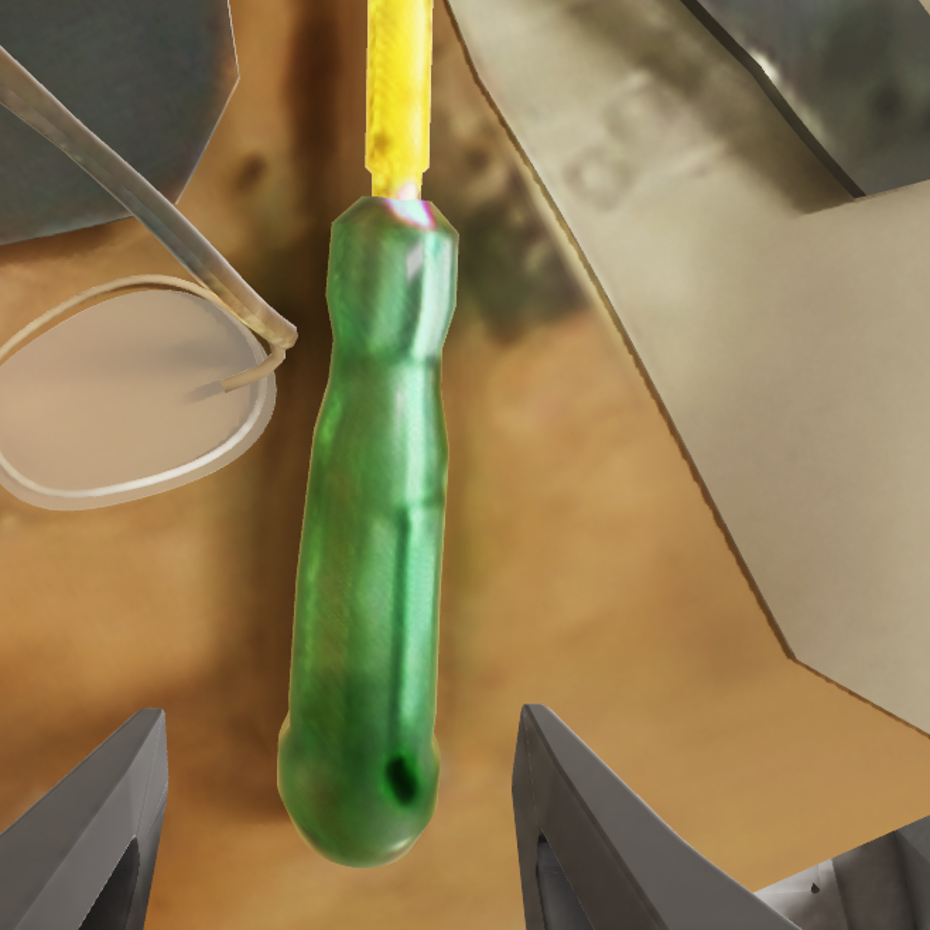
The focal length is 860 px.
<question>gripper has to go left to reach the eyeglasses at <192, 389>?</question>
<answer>yes</answer>
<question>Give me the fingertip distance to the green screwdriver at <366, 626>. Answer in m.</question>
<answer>0.027 meters</answer>
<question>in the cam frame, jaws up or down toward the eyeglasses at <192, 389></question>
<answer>up</answer>
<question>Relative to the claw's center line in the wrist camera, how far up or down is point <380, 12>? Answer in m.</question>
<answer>0.089 meters up</answer>
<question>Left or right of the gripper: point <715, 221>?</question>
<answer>right</answer>
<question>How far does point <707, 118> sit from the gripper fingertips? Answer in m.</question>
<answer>0.122 meters</answer>
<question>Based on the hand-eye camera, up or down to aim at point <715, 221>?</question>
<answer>up</answer>
